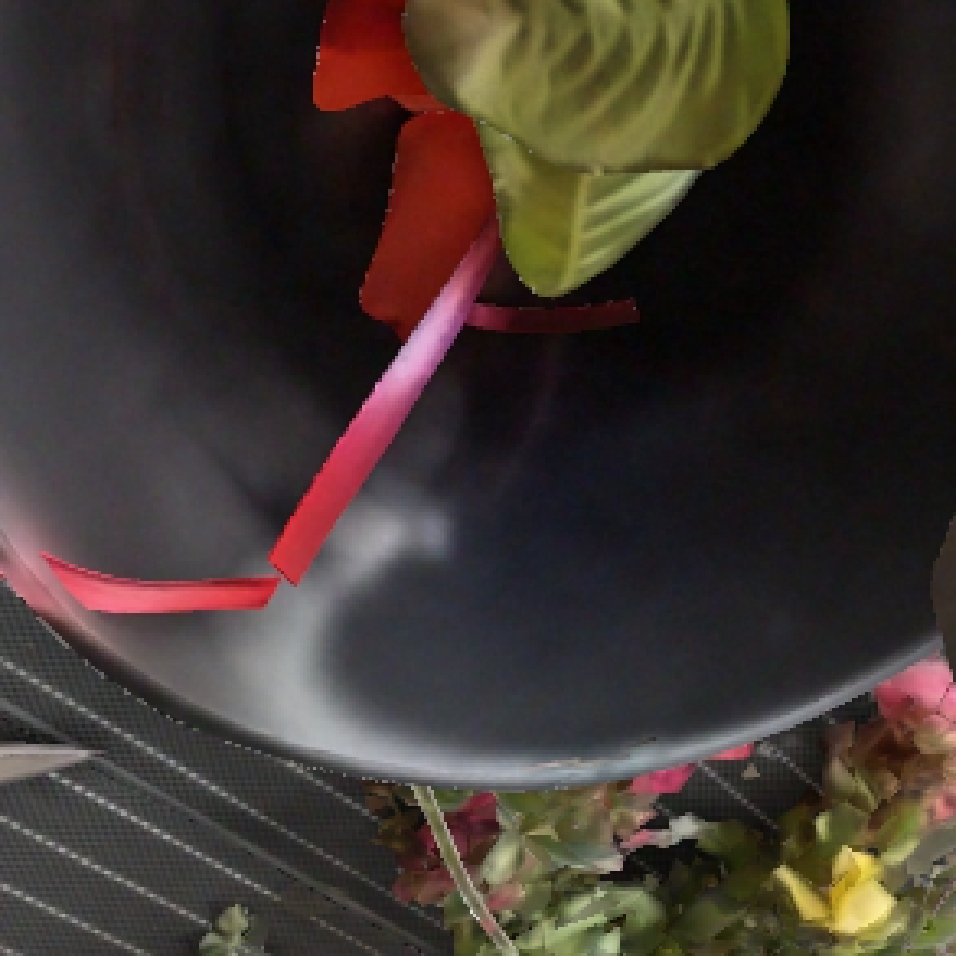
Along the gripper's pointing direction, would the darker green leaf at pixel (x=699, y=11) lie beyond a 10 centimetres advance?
Yes.

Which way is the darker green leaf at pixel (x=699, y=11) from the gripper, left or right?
Right.

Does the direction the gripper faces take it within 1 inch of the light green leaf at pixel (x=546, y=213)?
No.

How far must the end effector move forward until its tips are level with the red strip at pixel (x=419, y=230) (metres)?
0.152 metres.

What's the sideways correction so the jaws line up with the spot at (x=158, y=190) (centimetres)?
4.3 centimetres left.

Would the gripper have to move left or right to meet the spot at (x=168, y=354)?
Left.

